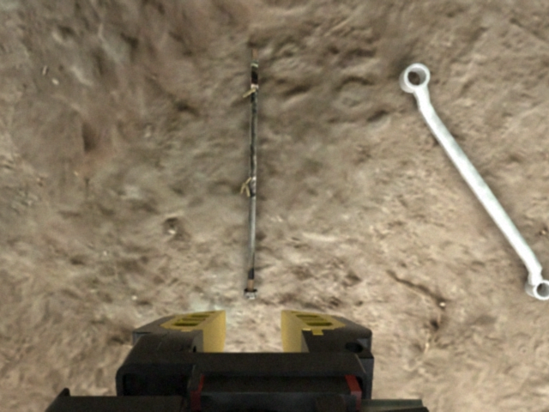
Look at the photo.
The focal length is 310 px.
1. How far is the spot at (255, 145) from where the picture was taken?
228 mm
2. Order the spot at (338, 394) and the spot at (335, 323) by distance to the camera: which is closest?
the spot at (338, 394)
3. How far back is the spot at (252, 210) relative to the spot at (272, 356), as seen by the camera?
141 mm
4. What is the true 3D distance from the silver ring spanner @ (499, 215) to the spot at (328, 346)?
201 mm
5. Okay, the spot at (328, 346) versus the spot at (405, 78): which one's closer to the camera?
the spot at (328, 346)
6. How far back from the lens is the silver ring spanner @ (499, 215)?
238 mm
